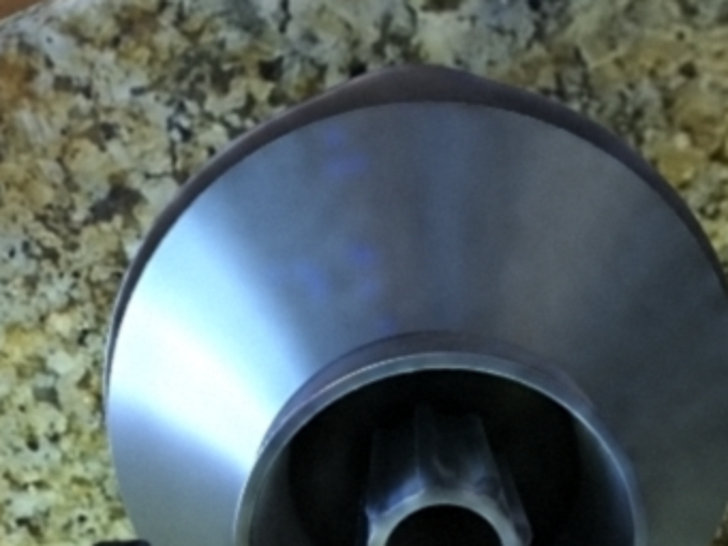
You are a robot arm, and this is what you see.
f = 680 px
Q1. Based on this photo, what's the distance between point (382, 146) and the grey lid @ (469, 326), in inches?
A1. Point (382, 146) and the grey lid @ (469, 326) are 1.5 in apart.

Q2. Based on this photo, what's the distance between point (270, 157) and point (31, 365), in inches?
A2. Point (270, 157) and point (31, 365) are 7.5 in apart.

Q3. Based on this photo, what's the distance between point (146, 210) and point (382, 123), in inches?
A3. Point (146, 210) and point (382, 123) are 6.2 in apart.

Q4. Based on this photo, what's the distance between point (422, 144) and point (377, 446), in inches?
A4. Point (422, 144) and point (377, 446) are 2.0 in apart.

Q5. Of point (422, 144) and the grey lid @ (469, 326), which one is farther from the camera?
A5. Of the grey lid @ (469, 326) and point (422, 144), the more distant from the viewpoint is point (422, 144).

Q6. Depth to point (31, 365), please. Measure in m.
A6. From where the picture was taken, point (31, 365) is about 0.270 m away.

